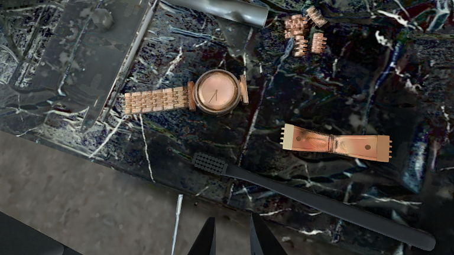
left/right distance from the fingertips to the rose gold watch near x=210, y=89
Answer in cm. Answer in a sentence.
The sideways correction needed to align the end effector with the rose gold watch near x=210, y=89 is 1.7 cm to the left.

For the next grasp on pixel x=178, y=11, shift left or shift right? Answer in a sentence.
The lateral correction needed for pixel x=178, y=11 is to the left.

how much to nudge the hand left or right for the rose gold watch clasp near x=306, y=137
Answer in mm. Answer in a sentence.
Centering the tool tip on the rose gold watch clasp near x=306, y=137 calls for a sideways translation of 63 mm to the right.

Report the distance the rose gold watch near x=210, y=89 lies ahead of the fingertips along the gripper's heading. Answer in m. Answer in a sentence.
The rose gold watch near x=210, y=89 lies ahead of the gripper tips, along the gripper axis, by 0.125 m.

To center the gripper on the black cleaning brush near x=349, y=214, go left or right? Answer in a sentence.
Measured against the claw, the black cleaning brush near x=349, y=214 lies right.

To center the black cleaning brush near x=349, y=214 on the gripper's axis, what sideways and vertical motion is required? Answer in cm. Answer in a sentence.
The in-plane displacement from the gripper axis to the black cleaning brush near x=349, y=214 amounts to 9.0 cm to the right and 5.3 cm down.

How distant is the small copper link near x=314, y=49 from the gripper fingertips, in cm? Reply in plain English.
Straight-line range from the fingertips to the small copper link near x=314, y=49: 17.0 cm.

